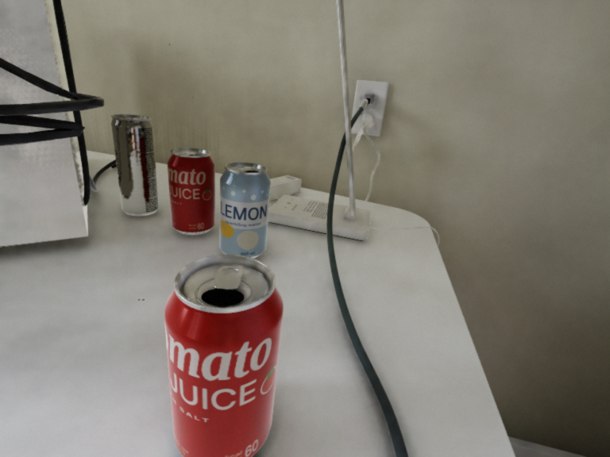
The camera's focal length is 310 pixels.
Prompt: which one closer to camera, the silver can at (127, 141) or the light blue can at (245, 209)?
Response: light blue can

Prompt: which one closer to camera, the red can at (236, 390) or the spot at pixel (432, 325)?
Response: red can at (236, 390)

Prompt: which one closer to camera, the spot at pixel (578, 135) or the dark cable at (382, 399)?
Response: dark cable at (382, 399)

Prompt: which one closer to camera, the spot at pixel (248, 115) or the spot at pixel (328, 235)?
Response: spot at pixel (328, 235)

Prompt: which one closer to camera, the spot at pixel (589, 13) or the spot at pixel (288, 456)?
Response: spot at pixel (288, 456)

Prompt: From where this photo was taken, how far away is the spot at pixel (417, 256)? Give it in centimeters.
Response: 50.6

